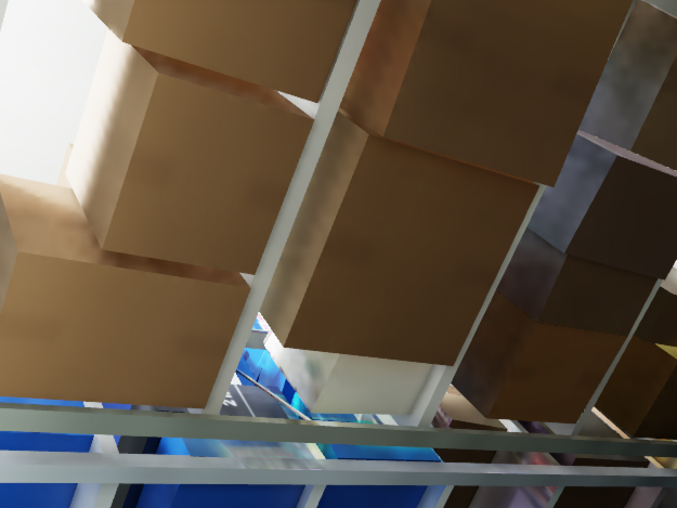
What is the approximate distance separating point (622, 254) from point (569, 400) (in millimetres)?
350

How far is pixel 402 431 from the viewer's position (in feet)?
4.96

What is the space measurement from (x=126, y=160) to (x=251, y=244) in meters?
0.22

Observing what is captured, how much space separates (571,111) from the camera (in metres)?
1.31

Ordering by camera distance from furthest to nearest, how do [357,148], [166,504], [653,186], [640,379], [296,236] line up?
[640,379] → [653,186] → [166,504] → [296,236] → [357,148]

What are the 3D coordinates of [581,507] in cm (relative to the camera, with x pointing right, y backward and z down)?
(61.5, -207.0, 64.2)

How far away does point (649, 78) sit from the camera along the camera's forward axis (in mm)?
1424

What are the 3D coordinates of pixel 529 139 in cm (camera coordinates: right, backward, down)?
(30.2, -129.2, -18.2)

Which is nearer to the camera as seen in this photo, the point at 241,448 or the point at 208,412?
the point at 208,412

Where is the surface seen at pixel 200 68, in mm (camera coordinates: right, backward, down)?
(-199, -1183, -268)

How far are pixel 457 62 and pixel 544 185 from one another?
0.34 m

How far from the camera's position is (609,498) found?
83.01 inches

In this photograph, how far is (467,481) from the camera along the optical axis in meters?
1.69

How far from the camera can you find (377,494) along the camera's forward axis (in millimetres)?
1636

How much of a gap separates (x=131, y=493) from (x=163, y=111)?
0.80m

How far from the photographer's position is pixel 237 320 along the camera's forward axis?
124.5cm

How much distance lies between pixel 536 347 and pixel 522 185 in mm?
372

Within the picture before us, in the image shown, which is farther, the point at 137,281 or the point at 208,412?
the point at 208,412

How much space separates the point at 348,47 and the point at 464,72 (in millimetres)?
178

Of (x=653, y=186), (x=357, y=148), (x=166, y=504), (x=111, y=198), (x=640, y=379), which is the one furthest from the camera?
(x=640, y=379)

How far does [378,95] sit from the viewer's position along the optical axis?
1.19 m

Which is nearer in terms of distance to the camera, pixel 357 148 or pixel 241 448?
pixel 357 148

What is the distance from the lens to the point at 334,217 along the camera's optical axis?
1.23 m
